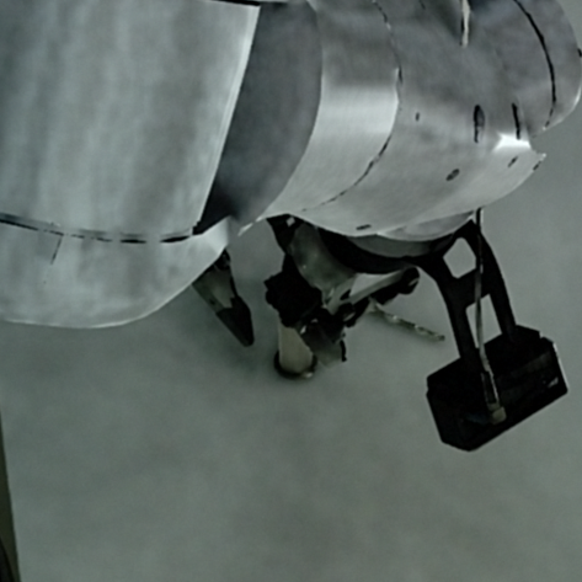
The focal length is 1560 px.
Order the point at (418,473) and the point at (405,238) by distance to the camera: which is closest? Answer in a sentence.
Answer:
When the point at (418,473) and the point at (405,238) are compared by distance to the camera, the closer is the point at (405,238).
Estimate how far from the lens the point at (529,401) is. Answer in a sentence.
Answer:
Seen from the camera, the point at (529,401) lies at a depth of 0.78 m.
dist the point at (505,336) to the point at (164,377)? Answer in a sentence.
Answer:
From the point at (505,336) to the point at (164,377) it is 0.26 m.
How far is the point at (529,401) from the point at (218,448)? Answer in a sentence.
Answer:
The point at (529,401) and the point at (218,448) sit about 0.22 m from each other.
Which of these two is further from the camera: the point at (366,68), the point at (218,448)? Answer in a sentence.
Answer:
Measured from the camera, the farther of the point at (366,68) and the point at (218,448) is the point at (218,448).
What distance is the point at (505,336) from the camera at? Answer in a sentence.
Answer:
The point at (505,336) sits 0.77 m from the camera.
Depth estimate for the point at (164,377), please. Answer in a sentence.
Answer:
The z-distance from the camera to the point at (164,377) is 0.95 m.
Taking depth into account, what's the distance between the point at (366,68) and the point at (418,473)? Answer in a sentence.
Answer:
Taking depth into account, the point at (366,68) and the point at (418,473) are 0.49 m apart.
